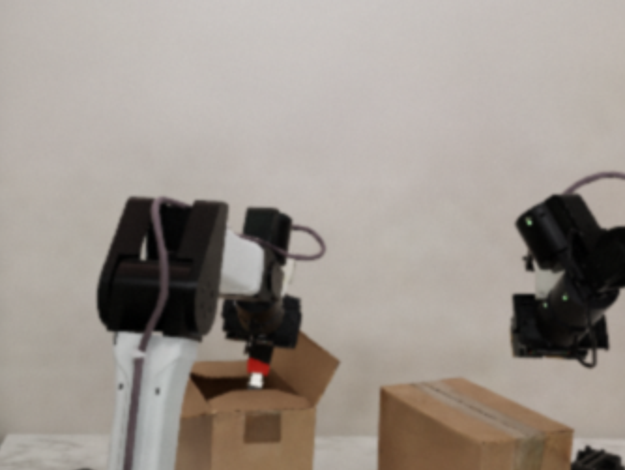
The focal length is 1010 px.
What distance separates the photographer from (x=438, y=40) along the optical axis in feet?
5.15

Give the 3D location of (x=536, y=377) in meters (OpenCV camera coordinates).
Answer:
(0.367, 0.234, 1.667)

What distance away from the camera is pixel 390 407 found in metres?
1.33

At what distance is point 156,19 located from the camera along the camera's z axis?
1.52m

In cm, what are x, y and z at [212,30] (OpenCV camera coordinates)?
(-15.2, -30.9, 153.2)

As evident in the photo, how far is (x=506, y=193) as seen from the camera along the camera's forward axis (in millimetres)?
1617

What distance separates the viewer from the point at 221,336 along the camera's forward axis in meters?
1.60

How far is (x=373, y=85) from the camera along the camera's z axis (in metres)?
1.57

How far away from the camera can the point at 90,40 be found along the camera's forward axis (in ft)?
4.97

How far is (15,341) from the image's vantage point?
156.7 centimetres

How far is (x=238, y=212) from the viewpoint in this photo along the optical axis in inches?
62.03

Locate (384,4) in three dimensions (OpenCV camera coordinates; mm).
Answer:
(109, -351, 1554)
